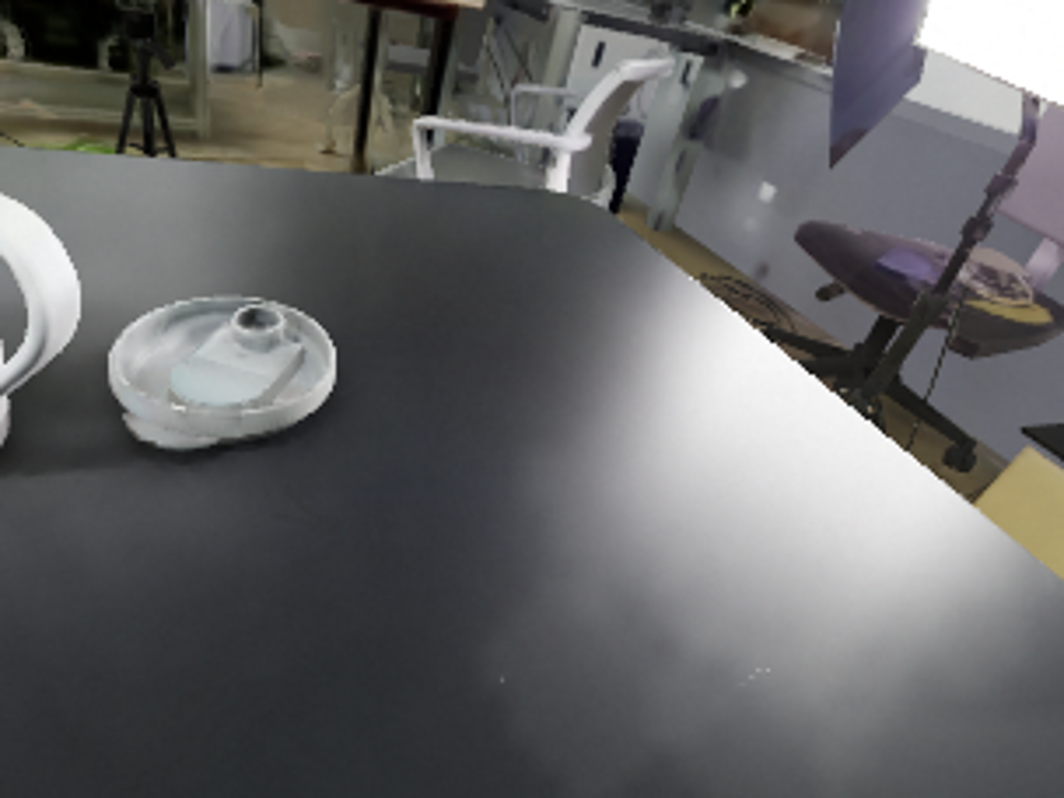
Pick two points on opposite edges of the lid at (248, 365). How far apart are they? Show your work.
Physical size: about 8.7 cm
Edge pixels: (112, 386), (335, 352)
Size in the image = sqrt((335 - 112)^2 + (386 - 352)^2) = 226 px
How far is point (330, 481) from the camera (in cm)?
25.6
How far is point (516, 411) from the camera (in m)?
0.320
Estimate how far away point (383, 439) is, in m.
0.283
